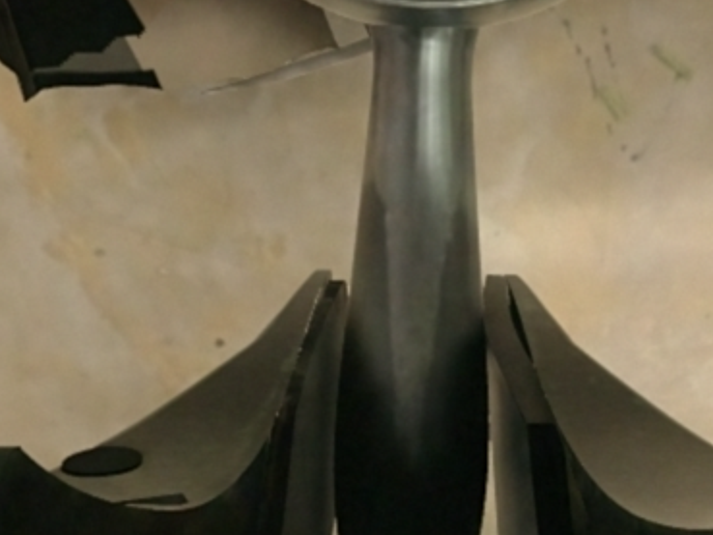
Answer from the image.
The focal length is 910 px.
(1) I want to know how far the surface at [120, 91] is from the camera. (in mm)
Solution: 215mm.
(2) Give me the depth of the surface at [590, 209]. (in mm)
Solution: 226mm.
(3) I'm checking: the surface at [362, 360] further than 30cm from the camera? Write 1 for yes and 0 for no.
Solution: 0
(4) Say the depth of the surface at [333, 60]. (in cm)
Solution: 15.7cm.
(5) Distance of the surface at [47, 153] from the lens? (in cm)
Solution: 22.2cm.
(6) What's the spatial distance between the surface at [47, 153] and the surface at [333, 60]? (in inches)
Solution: 3.8in.
